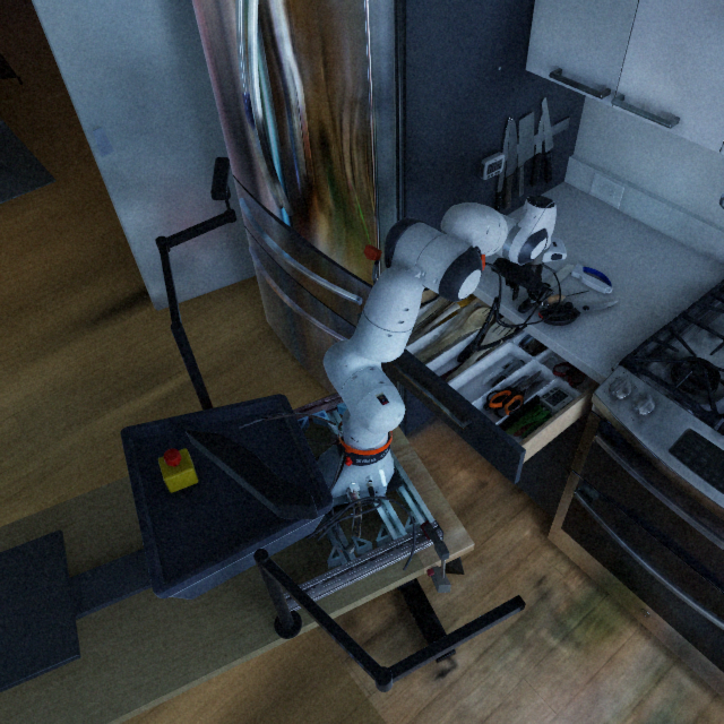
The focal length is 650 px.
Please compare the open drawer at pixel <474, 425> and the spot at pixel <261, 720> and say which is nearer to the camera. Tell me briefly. The open drawer at pixel <474, 425> is closer to the camera.
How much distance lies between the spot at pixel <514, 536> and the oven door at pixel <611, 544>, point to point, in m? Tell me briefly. Around 0.43 m, point to point.
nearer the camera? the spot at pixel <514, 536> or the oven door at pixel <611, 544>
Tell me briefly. It looks like the oven door at pixel <611, 544> is nearer.
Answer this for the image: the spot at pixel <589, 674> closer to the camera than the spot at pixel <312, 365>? yes
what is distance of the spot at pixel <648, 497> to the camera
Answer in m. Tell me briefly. Its depth is about 1.78 m.
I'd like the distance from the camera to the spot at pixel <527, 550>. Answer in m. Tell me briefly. Roughly 2.37 m.
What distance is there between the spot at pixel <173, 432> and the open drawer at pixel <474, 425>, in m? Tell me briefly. Approximately 0.79 m.
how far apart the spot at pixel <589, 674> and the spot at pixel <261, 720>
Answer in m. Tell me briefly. roughly 1.05 m
